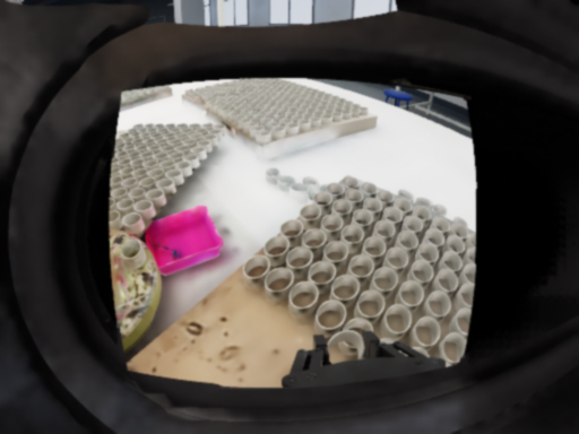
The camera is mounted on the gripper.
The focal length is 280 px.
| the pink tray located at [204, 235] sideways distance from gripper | Left 0.16 m. |
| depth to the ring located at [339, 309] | 0.26 m. |
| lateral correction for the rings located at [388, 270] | Right 0.07 m. |
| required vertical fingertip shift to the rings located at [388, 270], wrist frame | Up 0.04 m. |
